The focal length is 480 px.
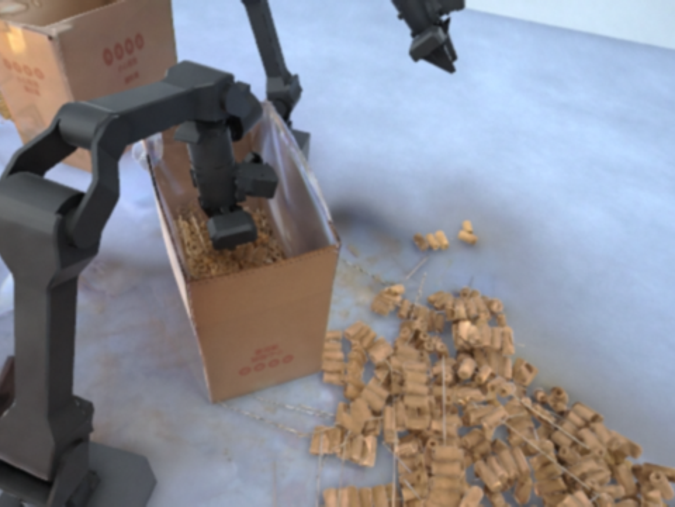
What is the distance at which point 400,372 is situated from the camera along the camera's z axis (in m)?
0.81

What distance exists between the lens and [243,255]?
84.5 cm

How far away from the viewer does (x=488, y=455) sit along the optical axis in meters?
0.76

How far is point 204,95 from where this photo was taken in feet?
1.77

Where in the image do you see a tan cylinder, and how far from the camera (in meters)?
(456,311), 0.884 meters

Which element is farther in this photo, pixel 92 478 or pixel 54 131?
pixel 92 478

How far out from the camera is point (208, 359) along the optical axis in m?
0.68

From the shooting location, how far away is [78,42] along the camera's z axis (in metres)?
0.97

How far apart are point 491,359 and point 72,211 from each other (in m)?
0.70

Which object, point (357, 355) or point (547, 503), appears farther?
point (357, 355)

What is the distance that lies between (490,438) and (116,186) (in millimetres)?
682

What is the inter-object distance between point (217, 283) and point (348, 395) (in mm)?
346

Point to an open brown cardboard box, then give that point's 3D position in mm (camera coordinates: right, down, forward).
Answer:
(253, 306), at (-109, 69, 625)

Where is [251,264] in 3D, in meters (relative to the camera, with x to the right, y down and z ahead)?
(-0.151, 0.019, 0.837)

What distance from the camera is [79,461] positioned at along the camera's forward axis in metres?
0.51

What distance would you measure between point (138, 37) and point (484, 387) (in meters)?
1.07

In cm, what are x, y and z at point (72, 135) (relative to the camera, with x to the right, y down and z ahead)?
(-22.9, -10.1, 41.6)

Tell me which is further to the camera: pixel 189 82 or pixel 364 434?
pixel 364 434

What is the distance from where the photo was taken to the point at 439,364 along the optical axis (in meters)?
0.87
